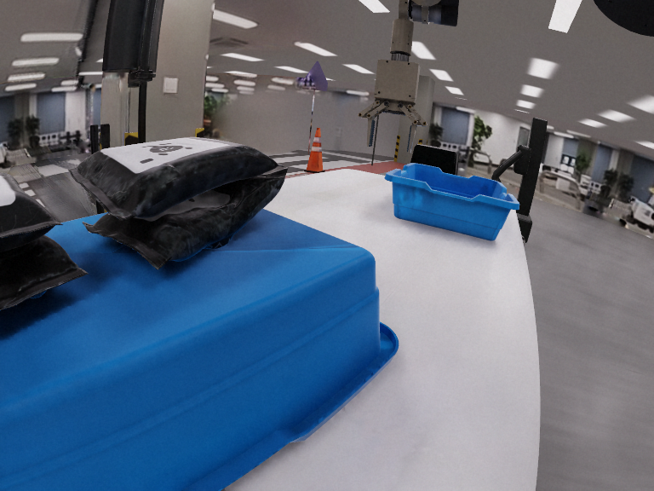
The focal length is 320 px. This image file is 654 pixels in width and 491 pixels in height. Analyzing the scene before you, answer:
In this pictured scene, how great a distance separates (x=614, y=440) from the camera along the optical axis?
73.0 cm

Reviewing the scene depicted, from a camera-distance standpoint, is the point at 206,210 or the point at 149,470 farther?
the point at 206,210

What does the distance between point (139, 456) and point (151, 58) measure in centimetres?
180.7

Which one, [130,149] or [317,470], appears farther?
[130,149]

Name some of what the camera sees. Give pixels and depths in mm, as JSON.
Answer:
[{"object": "blue bin", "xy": [418, 186], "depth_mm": 493}, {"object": "black packet", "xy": [147, 186], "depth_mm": 130}]

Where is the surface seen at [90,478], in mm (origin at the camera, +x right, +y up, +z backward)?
(-86, -85, -69)

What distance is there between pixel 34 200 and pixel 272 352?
0.13 metres

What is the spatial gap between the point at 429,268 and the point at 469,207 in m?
0.18

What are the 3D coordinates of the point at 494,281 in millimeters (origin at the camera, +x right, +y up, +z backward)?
(208, -45, -352)

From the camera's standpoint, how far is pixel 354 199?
657mm

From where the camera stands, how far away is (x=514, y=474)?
12.2cm

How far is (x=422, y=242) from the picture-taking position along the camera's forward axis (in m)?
0.46

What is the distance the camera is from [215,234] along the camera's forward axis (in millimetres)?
167

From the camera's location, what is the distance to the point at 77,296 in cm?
11.1

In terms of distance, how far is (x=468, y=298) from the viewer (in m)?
0.31

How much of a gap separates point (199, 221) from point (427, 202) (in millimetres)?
430

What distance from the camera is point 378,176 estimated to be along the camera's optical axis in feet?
3.30
